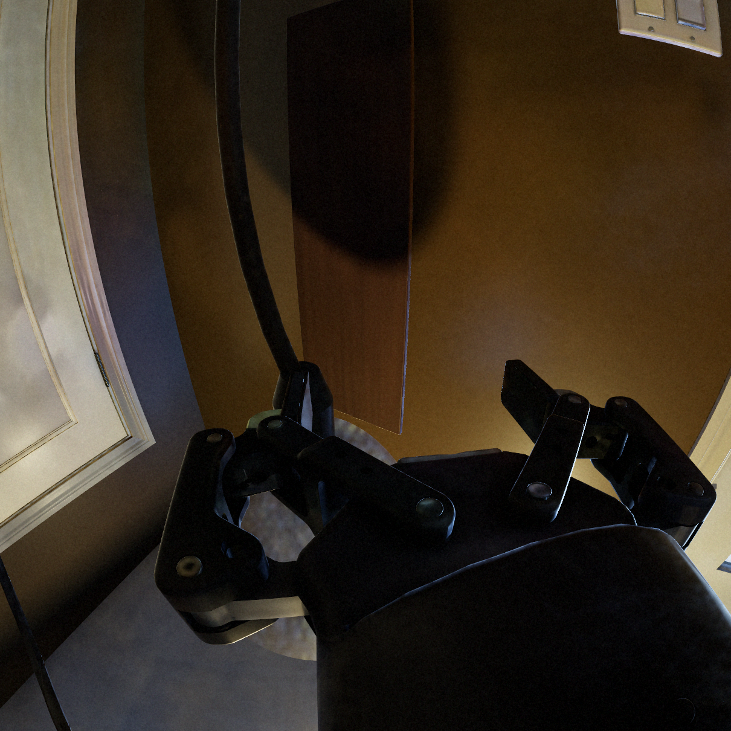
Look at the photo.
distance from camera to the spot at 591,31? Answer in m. 0.236 metres
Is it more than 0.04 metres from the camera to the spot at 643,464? yes
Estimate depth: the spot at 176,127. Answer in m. 0.617 metres
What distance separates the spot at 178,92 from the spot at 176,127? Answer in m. 0.078 metres
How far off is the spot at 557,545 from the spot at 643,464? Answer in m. 0.088 metres
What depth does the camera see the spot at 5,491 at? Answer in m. 0.569 metres
